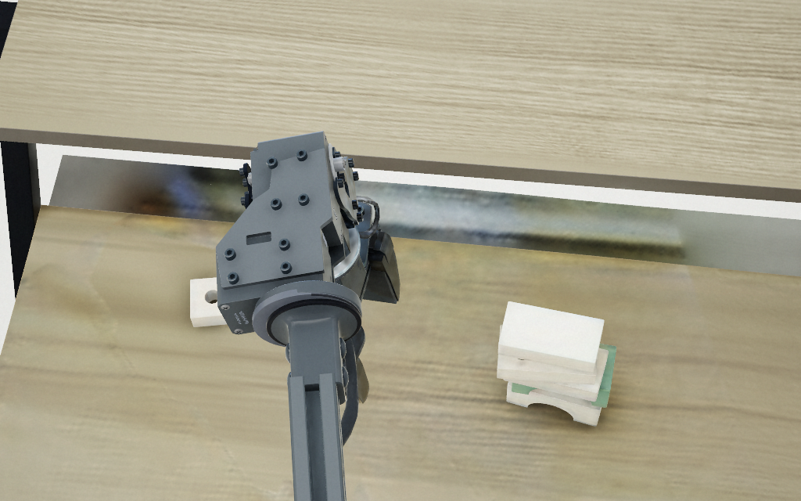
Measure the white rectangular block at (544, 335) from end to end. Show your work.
Physical size ~ 5.8 cm
Edge pixels: (502, 327), (599, 346)
Apparent size = sqrt((599 - 502)**2 + (346 - 327)**2) = 99 px
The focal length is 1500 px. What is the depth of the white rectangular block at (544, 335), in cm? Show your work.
Depth = focal length * physical size / apparent size = 1500 * 5.8 / 99 = 87.9 cm
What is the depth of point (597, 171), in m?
0.904
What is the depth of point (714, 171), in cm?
90.1
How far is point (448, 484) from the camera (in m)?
0.956
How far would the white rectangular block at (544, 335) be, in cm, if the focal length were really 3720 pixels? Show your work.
Depth = focal length * physical size / apparent size = 3720 * 5.8 / 99 = 217.9 cm
